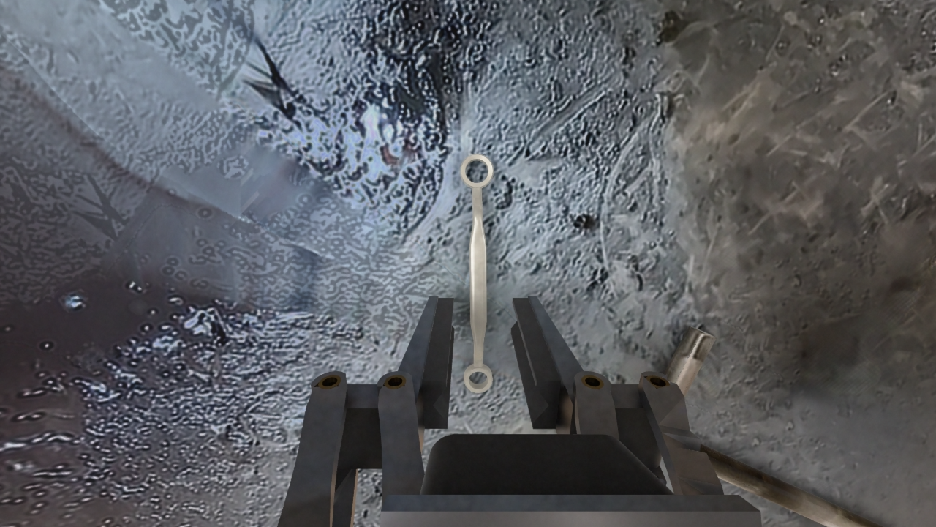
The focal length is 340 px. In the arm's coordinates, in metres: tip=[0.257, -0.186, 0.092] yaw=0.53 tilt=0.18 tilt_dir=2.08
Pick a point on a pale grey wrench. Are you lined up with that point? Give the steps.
Pale grey wrench: at (475, 271)
Going straight down, the gripper lands at: (482, 313)
Error right in the image: about -0.003 m
Error up in the image: about 0.021 m
Image right, in the arm's axes = (cos(yaw), sin(yaw)) = (cos(0.53), sin(0.53)) = (0.863, 0.506)
Image up, in the arm's axes = (-sin(yaw), cos(yaw)) = (-0.506, 0.863)
Move = error right * image right + error up * image up = -0.003 * (0.863, 0.506) + 0.021 * (-0.506, 0.863) = (-0.013, 0.017) m
Goal = tip + move = (0.257, -0.186) + (-0.013, 0.017) = (0.244, -0.169) m
Distance to move = sqrt((-0.013)^2 + 0.017^2) = 0.021 m
Lined up (within 0.02 m)? 0.021 >= 0.02, so no
